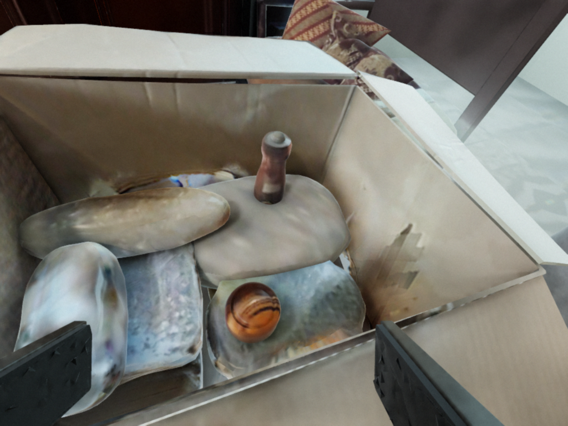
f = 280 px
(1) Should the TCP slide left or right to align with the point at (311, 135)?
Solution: right
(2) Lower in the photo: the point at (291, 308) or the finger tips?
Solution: The finger tips.
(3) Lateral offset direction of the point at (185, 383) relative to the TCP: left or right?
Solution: left
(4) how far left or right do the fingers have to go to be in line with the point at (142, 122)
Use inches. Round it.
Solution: left: 6
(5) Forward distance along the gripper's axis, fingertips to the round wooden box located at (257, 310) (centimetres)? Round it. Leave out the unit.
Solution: 23
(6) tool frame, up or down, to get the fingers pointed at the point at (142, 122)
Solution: up
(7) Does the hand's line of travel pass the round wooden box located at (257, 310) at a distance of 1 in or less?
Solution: No.
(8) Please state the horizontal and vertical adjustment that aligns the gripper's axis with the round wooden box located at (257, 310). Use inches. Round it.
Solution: left: 1 and down: 3
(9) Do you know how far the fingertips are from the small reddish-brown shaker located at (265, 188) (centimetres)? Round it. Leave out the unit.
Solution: 33
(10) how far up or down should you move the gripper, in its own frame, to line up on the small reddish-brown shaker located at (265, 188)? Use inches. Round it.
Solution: up: 3
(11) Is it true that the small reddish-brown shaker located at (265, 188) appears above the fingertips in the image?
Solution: Yes.
